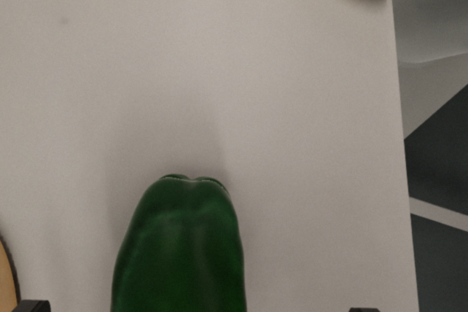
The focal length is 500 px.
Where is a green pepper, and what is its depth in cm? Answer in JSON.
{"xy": [173, 310], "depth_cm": 24.4}
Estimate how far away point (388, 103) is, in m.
0.28
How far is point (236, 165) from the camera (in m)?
0.29
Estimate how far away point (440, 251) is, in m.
1.11
